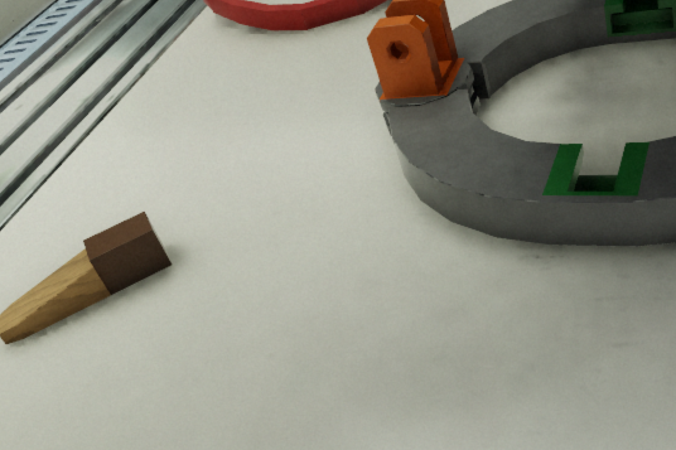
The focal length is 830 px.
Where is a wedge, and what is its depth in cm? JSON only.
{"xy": [105, 253], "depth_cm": 26.7}
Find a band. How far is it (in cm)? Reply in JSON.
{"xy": [288, 14], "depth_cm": 40.3}
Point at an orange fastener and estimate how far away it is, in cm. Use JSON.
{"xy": [411, 62], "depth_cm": 28.5}
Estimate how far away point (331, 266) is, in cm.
25.8
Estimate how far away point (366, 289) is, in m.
0.245
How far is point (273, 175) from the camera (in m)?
0.309
